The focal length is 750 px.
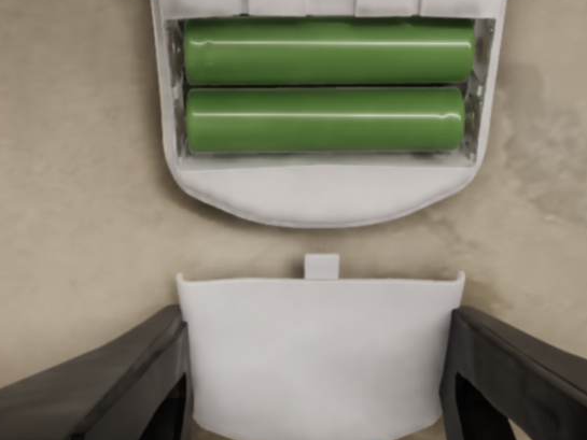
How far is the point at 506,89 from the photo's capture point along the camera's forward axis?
132 mm

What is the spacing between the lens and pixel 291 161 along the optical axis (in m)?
0.12

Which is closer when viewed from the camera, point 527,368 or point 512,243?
point 527,368

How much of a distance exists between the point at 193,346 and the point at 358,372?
0.103 feet

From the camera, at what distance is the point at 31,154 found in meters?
0.13

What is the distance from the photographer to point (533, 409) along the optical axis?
0.10 m

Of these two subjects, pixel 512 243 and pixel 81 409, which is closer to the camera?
pixel 81 409

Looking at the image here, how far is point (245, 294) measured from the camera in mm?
133

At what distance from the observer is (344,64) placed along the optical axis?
0.11 m

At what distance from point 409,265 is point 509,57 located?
4.2 cm

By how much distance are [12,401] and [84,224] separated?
0.06 meters

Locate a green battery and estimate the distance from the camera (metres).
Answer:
(375, 121), 0.116 metres

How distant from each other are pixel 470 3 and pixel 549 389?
0.178 ft

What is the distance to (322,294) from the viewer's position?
0.13m

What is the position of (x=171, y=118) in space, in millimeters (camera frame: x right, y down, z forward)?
(-19, -16, 117)

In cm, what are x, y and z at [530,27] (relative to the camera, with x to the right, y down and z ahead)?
(4.0, -3.2, 12.7)

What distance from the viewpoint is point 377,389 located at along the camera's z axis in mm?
144

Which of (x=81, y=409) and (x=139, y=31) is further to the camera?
(x=139, y=31)
